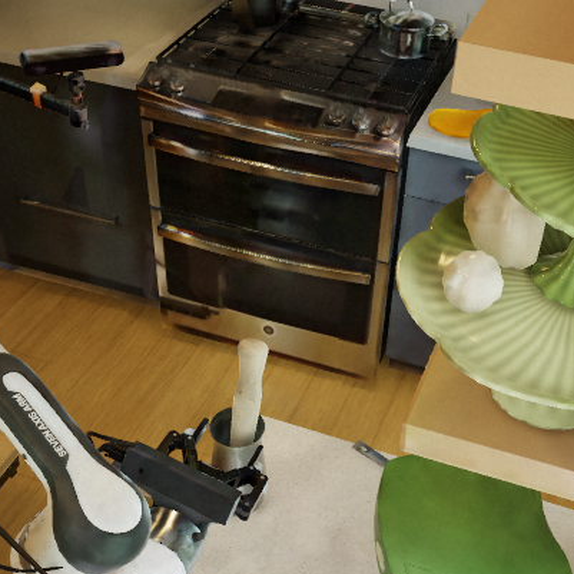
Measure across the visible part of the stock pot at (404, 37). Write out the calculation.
Actual size: about 20.6 cm
Edges: (372, 11), (429, 48)
Apparent size = sqrt((429 - 372)^2 + (48 - 11)^2) = 68 px
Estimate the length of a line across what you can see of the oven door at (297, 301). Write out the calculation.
Actual size: about 74.5 cm
Edges: (156, 269), (383, 322)
Apparent size = sqrt((383 - 156)^2 + (322 - 269)^2) = 233 px
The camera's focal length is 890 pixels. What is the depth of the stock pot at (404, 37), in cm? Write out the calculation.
Distance = focal length * actual size / apparent size = 890 * 20.6 / 68 = 269.6 cm
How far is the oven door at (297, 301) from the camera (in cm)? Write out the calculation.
Distance = focal length * actual size / apparent size = 890 * 74.5 / 233 = 284.6 cm
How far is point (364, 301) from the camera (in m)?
2.655
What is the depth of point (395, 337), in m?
2.800
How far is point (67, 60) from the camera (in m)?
1.534
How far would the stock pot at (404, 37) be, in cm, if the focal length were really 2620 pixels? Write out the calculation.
Distance = focal length * actual size / apparent size = 2620 * 20.6 / 68 = 793.7 cm
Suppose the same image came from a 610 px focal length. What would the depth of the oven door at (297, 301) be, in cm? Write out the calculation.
Distance = focal length * actual size / apparent size = 610 * 74.5 / 233 = 195.0 cm
